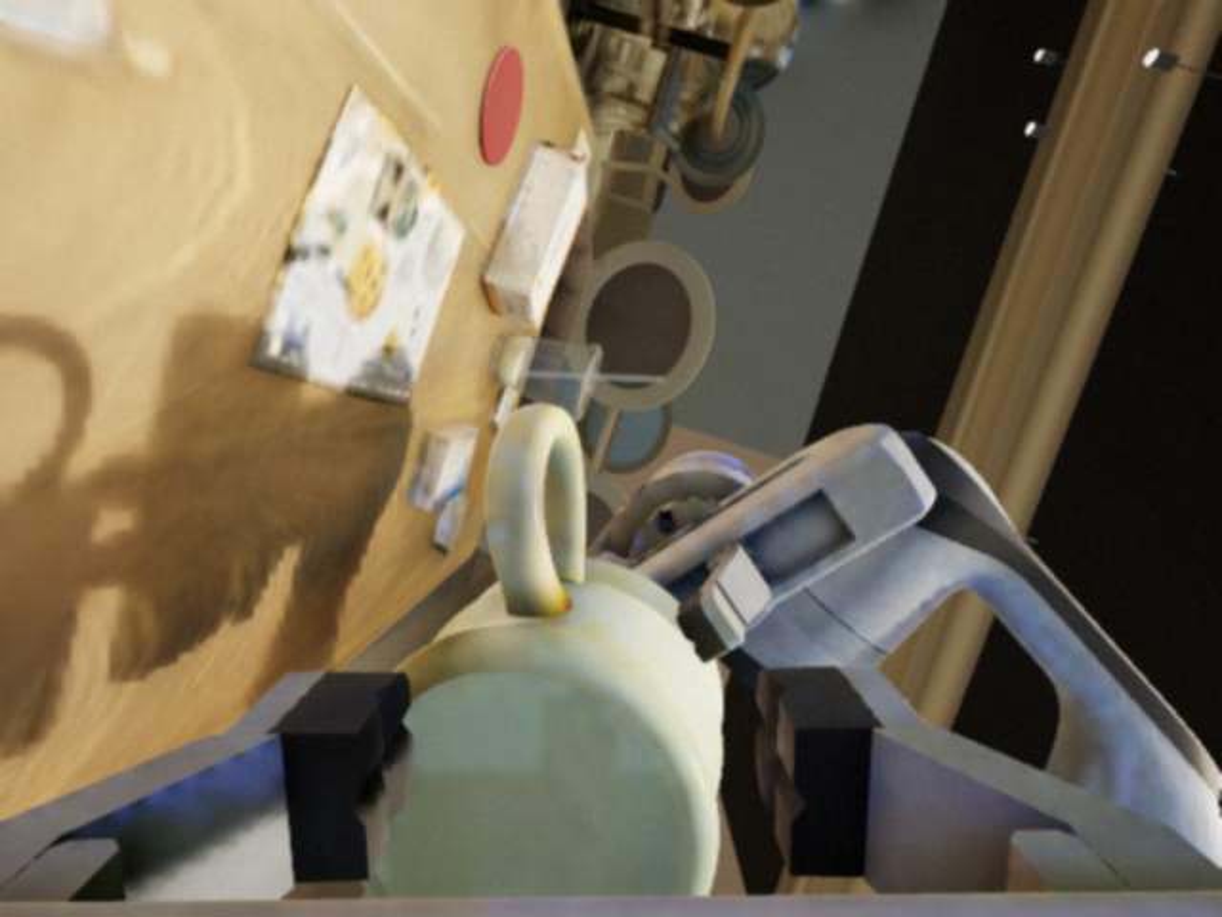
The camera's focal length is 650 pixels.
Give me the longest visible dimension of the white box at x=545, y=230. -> Roughly 179 mm at its longest.
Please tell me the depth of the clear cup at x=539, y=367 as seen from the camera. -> It's about 741 mm away.
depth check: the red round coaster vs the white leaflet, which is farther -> The red round coaster is the farther one.
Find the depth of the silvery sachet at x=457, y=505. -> Approximately 790 mm.
